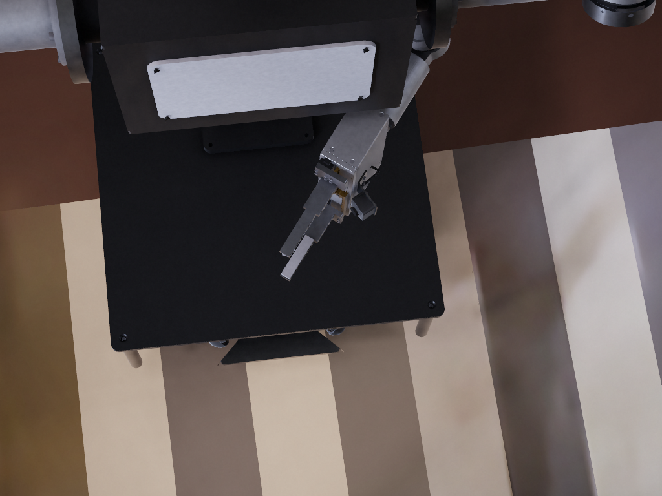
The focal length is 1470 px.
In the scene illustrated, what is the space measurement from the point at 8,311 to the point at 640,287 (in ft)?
3.580

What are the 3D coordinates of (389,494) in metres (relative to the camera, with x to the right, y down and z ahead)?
(0.097, 0.410, 2.438)

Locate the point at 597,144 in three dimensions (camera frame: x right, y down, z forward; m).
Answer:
(0.475, -0.185, 2.615)

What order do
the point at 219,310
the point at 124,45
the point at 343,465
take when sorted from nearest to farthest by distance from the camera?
the point at 124,45, the point at 219,310, the point at 343,465

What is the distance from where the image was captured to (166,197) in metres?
2.233

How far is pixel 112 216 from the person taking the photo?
2223 mm

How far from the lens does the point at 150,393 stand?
2474 millimetres

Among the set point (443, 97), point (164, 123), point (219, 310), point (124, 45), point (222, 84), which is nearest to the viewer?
point (124, 45)

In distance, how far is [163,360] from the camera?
2490 mm

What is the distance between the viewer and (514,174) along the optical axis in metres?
2.596

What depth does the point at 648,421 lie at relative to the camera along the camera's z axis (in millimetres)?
2482

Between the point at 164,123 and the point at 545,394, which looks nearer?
the point at 164,123

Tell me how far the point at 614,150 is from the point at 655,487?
59.9 centimetres

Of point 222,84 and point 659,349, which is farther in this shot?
point 659,349

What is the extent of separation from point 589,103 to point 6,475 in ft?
3.963

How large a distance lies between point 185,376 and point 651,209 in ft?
2.847

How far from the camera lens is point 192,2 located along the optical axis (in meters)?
1.326

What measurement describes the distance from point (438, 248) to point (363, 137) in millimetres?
996

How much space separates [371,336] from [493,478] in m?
0.315

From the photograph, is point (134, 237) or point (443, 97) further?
point (443, 97)

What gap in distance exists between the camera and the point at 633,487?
2.450 metres

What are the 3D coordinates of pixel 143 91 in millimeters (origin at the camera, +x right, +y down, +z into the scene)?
(-182, -152, 1424)

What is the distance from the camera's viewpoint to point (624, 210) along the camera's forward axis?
2.583 meters
